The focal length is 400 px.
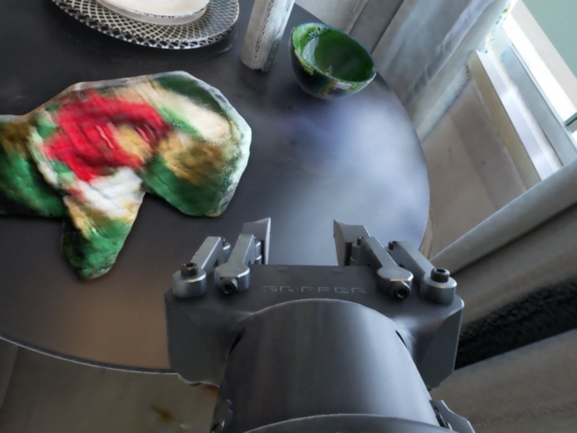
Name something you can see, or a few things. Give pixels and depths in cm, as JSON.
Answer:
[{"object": "green bowl", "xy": [331, 51], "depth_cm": 63.2}, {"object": "grey cylinder", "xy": [269, 21], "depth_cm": 53.3}]

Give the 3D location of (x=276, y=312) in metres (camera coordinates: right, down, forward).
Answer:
(-0.003, 0.023, 0.095)

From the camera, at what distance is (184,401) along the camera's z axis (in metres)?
1.014

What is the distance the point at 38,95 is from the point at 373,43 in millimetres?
669

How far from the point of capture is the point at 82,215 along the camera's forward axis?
14.60 inches

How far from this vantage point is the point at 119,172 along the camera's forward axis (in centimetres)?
40.9

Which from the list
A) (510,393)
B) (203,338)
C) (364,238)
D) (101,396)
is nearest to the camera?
(203,338)

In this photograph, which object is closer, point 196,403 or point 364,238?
point 364,238

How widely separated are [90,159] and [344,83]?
1.093 feet

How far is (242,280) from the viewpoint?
0.124m

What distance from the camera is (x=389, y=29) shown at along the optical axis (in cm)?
72.8

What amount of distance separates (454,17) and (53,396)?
112.2 cm

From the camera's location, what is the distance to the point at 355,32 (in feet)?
2.796

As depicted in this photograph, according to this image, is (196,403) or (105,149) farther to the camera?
(196,403)

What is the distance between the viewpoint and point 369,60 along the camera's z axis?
0.606 m

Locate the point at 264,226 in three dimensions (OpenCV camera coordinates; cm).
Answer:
(-1.2, 0.5, 19.7)

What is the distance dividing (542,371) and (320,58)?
513 mm

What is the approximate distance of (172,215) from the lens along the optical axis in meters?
0.411
